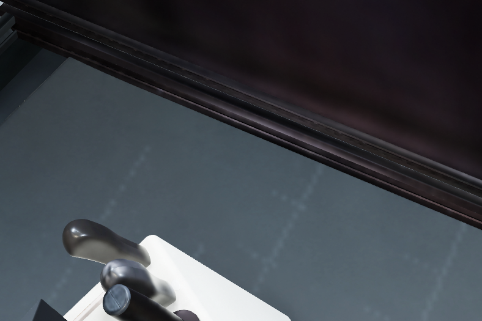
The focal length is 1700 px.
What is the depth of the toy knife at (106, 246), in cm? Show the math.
True size ≈ 1.6 cm
Opposite edges: (103, 263), (111, 229)
Apparent size = √((111 − 103)² + (263 − 229)²) = 35 px
Distance from the camera = focal length × true size ÷ apparent size = 1700 × 1.6 ÷ 35 = 77.7 cm
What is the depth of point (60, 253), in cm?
99.1
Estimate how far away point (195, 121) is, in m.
1.058
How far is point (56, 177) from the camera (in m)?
1.031
